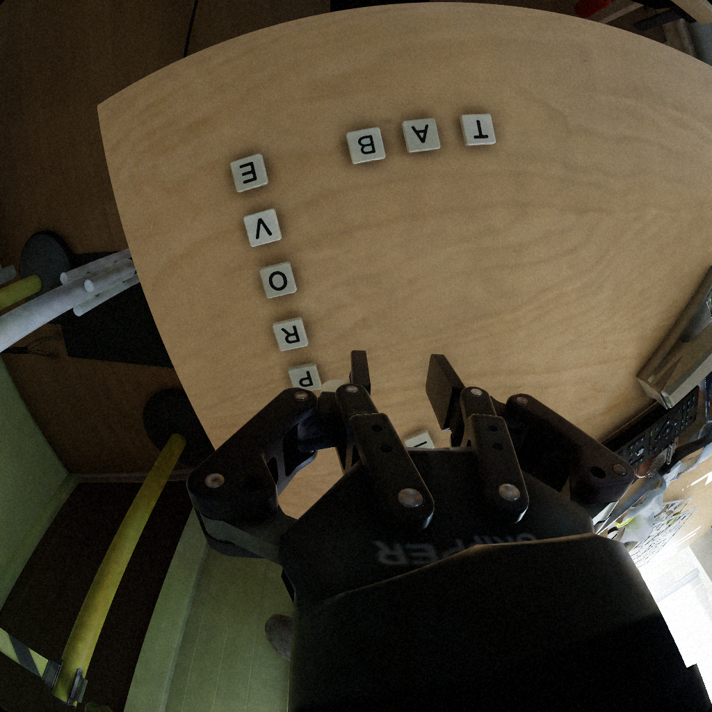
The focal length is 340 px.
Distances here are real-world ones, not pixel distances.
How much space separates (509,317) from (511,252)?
4.3cm

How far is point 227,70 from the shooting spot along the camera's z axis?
0.141 metres

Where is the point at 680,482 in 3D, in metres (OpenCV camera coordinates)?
(0.481, 0.188, 0.324)

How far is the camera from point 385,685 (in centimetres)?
2.7

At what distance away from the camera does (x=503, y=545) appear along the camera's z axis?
41mm

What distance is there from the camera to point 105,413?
113.7 cm

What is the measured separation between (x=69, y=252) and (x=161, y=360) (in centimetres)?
51.3

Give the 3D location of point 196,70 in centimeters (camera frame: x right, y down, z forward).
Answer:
(-9.4, -16.8, 13.8)

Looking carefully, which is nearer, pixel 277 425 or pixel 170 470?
pixel 277 425

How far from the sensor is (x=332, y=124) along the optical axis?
16.0cm

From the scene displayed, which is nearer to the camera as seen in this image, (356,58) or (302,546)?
(302,546)

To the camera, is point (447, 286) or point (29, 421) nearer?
point (447, 286)

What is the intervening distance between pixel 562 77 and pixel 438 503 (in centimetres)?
24.8

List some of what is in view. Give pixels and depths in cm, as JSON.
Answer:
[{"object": "yellow pole", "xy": [162, 427], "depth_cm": 108.4}, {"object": "white letter tile", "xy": [266, 220], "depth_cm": 17.9}, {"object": "white coat stand", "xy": [76, 292], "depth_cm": 37.3}, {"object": "openwork rose panel", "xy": [631, 551], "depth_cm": 32.3}]

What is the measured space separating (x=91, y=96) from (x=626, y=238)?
4.393 ft

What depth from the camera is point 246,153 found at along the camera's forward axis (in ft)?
0.541

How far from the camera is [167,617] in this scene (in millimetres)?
652

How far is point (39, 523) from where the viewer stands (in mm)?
977
